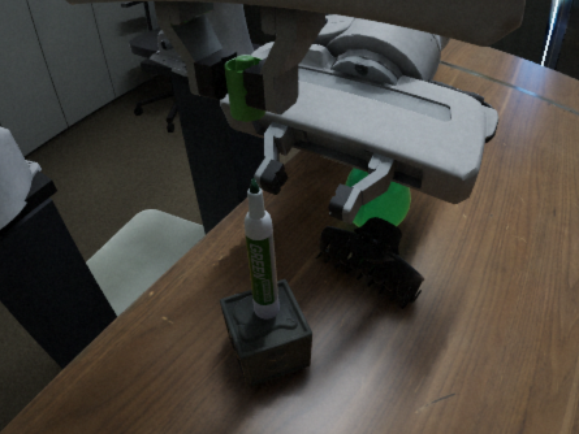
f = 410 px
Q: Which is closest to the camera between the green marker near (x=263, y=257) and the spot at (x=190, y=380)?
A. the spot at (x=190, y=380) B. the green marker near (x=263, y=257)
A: B.
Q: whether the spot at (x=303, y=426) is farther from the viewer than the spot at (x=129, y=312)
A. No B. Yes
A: A.
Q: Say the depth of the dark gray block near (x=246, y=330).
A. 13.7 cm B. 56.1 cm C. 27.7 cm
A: C.
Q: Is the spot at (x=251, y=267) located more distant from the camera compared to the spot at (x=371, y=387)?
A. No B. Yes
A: A.
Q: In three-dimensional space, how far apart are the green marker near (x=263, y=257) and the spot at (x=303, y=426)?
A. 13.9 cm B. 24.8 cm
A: A.
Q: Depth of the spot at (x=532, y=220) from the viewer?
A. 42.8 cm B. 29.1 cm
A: A.
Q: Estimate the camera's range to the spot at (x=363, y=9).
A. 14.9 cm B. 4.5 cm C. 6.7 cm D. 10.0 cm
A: D.
